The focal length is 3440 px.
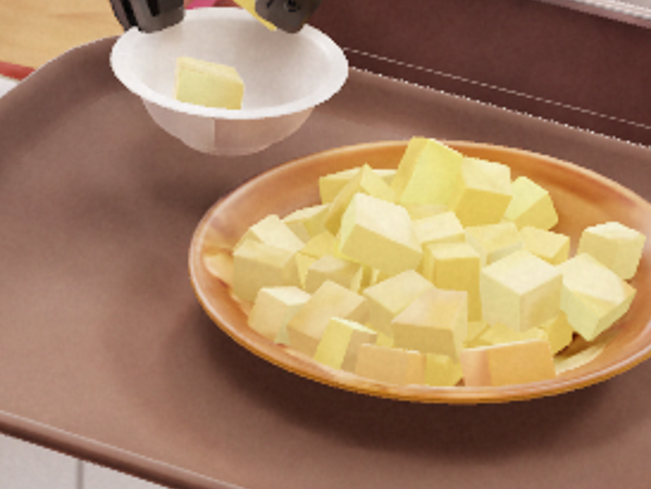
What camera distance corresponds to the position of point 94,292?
1353 millimetres

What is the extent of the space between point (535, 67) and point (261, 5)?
13.11 inches

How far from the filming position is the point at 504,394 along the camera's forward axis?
4.082ft

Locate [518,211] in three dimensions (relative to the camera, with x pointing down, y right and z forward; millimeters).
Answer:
(-13, 76, 1361)

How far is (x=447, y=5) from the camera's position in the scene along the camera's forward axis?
1.70 m

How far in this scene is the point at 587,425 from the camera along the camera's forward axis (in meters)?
1.28

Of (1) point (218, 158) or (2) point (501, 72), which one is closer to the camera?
(1) point (218, 158)

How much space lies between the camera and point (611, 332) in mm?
1310

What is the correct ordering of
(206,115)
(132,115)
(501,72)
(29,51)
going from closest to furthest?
(206,115) → (132,115) → (501,72) → (29,51)

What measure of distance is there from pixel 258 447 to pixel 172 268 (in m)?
0.13

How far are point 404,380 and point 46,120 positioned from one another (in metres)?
0.28

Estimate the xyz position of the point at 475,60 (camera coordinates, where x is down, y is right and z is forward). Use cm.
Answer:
(-9.1, 7.5, 170.8)

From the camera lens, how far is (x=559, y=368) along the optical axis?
129.2cm

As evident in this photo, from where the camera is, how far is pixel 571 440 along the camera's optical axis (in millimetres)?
1272

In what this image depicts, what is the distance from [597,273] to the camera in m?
1.31

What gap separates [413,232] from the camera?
130.2cm

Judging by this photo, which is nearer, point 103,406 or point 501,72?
point 103,406

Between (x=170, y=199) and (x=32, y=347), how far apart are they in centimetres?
12.6

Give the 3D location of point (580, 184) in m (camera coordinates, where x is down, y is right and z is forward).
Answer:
(-0.024, 0.103, 1.386)

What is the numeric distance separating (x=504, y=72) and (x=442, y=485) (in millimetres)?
494

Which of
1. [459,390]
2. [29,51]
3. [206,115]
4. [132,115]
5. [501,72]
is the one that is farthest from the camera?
[29,51]

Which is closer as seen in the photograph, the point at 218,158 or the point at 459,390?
the point at 459,390

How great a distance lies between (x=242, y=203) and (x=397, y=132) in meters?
0.13
